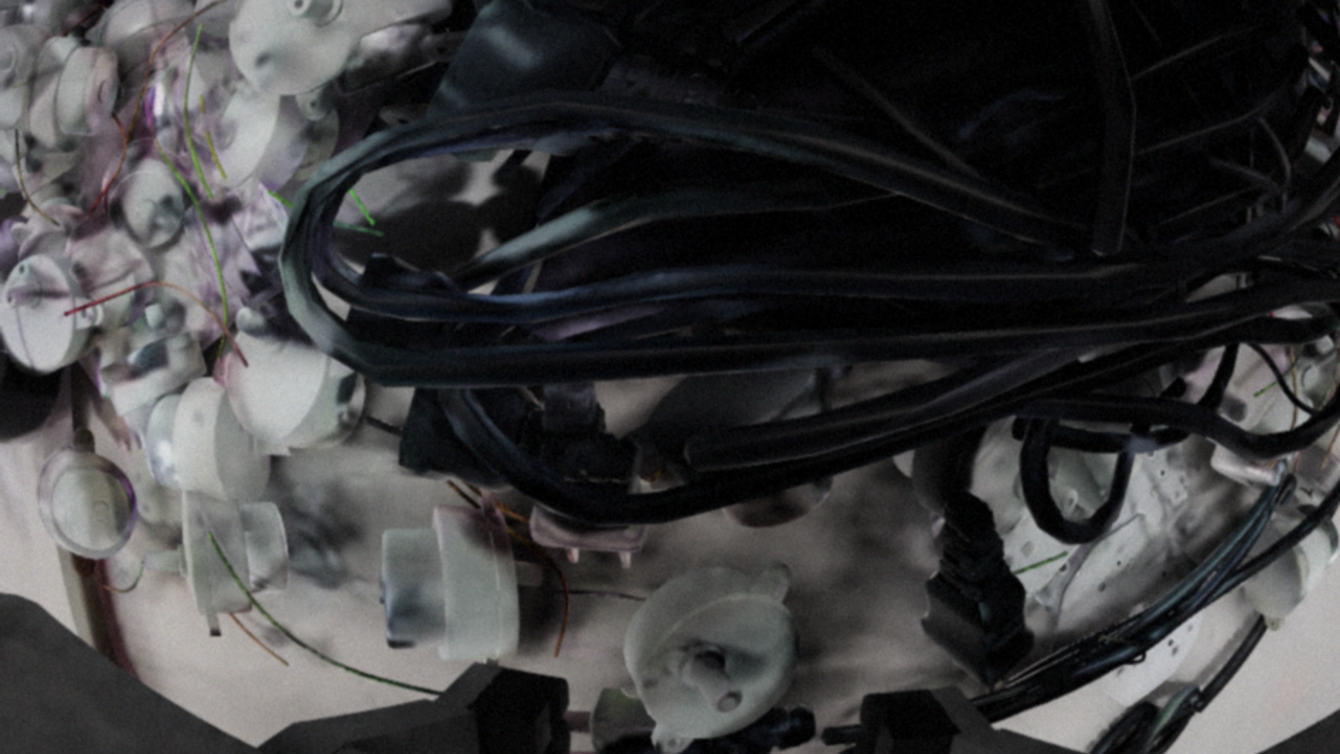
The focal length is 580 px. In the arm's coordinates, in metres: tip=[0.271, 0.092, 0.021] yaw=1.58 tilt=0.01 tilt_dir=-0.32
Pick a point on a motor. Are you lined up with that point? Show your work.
Motor: pixel (724, 631)
Spot straight below the gripper: (715, 679)
Offset right in the image ≈ 0.001 m
Offset up in the image ≈ 0.010 m
Image right, in the arm's axes = (cos(yaw), sin(yaw)) = (cos(1.58), sin(1.58)) = (-0.009, 1.000)
Image up, in the arm's axes = (-sin(yaw), cos(yaw)) = (-1.000, -0.009)
Move = offset right · image right + offset up · image up = 0.001 · (-0.009, 1.000) + 0.010 · (-1.000, -0.009) = (-0.010, 0.001) m
New position = tip + move = (0.271, 0.092) + (-0.010, 0.001) = (0.261, 0.093) m
Length of the move = √((-0.010)² + 0.001²) = 0.010 m
Lined up (within 0.02 m)? 0.010 < 0.02, so yes
